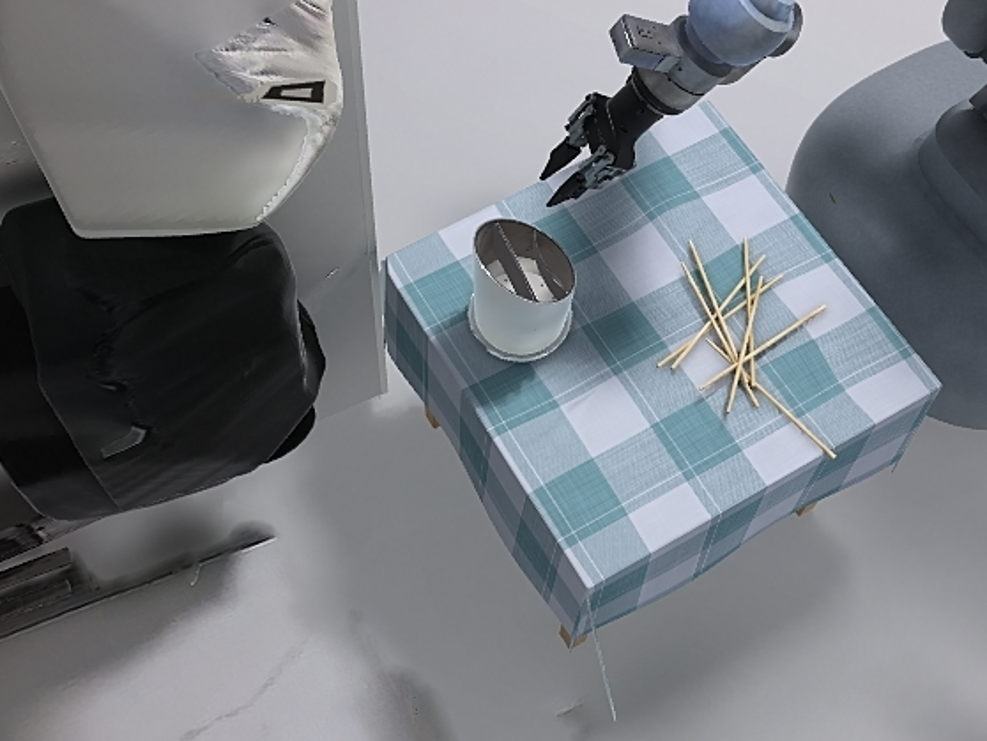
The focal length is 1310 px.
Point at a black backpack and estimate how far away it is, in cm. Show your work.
Location: (230, 336)
Opposite edges: (37, 374), (297, 280)
Apparent size = sqrt((297 - 37)^2 + (374 - 280)^2) = 276 px
Real size ≈ 27.5 cm
Depth = focal length * real size / apparent size = 1310 * 27.5 / 276 = 130.5 cm
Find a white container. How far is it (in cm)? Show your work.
Location: (527, 269)
Opposite edges: (524, 221), (524, 353)
Apparent size = 353 - 221 = 132 px
Real size ≈ 15.4 cm
Depth = focal length * real size / apparent size = 1310 * 15.4 / 132 = 152.8 cm
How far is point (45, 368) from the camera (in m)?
1.256
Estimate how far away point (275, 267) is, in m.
1.321
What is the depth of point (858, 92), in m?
1.943
